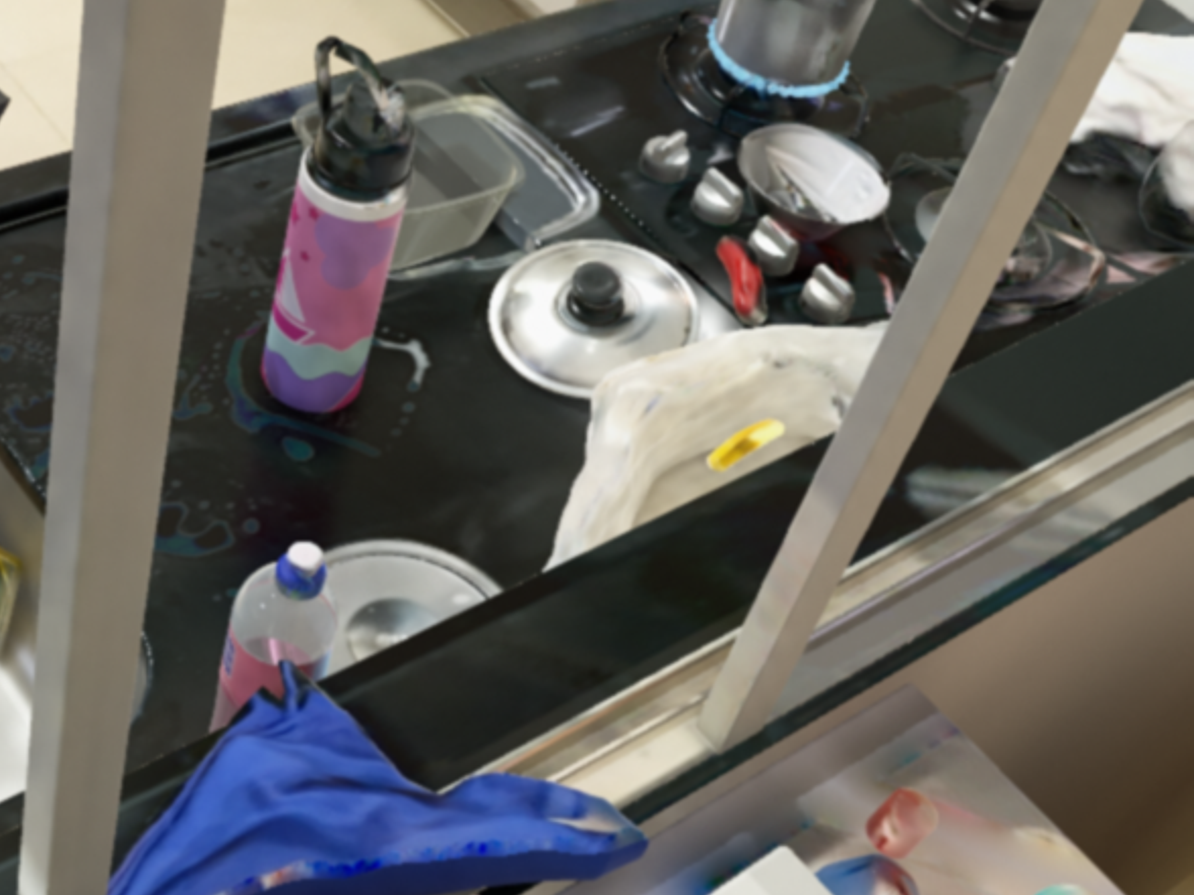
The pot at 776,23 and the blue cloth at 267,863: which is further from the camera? the pot
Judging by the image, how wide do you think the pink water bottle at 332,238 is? around 0.07m
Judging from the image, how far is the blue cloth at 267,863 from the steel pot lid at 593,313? around 0.73m
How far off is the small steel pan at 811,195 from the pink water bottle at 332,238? around 0.52m
